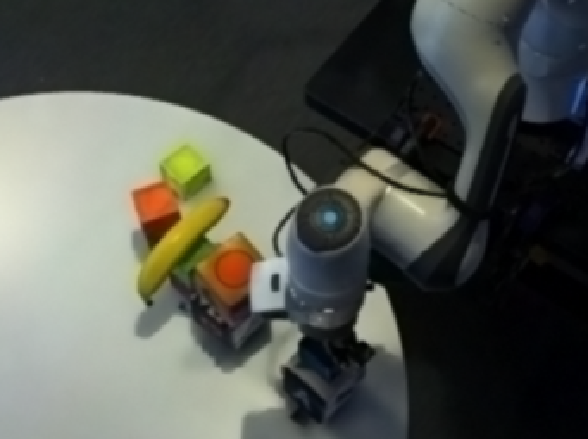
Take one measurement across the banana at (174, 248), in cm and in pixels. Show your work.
Real size ≈ 16.5 cm
Edges: (138, 294), (216, 197)
Size in pixels = √((216 - 138)² + (294 - 197)²) = 124 px
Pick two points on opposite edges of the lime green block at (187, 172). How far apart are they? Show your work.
Real size ≈ 7.2 cm
Edges: (172, 151), (200, 189)
Size in pixels = √((200 - 172)² + (189 - 151)²) = 47 px
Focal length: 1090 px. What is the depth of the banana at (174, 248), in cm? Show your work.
Distance = focal length · real size / size in pixels = 1090 · 16.5 / 124 = 145.0 cm
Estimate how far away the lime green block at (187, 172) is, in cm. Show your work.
Distance = focal length · real size / size in pixels = 1090 · 7.2 / 47 = 167.0 cm
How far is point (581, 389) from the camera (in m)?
2.26
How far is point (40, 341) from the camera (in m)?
1.50
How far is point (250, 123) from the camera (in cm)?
258.9
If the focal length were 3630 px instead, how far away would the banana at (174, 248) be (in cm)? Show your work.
Distance = focal length · real size / size in pixels = 3630 · 16.5 / 124 = 483.0 cm
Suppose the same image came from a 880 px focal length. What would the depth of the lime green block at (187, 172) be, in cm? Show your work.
Distance = focal length · real size / size in pixels = 880 · 7.2 / 47 = 134.8 cm
